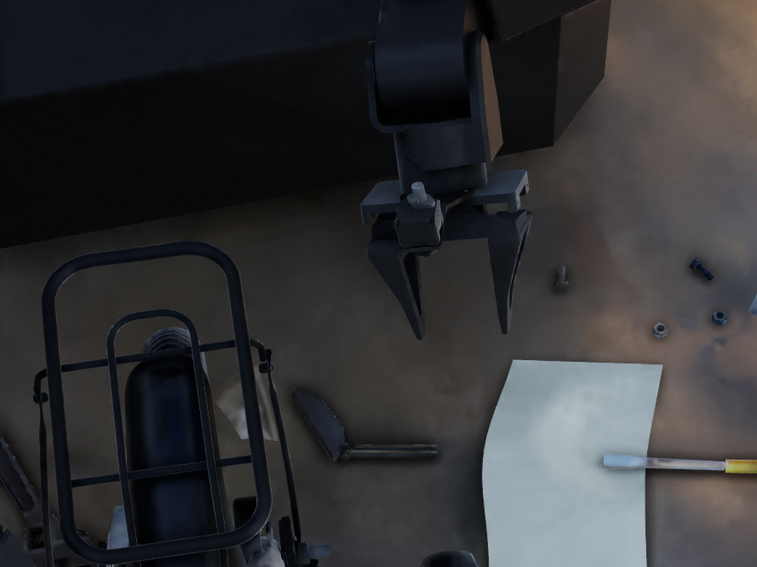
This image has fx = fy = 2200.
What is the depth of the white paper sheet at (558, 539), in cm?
177.1
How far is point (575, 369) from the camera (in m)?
1.846
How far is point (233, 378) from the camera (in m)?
1.850
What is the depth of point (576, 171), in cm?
194.7
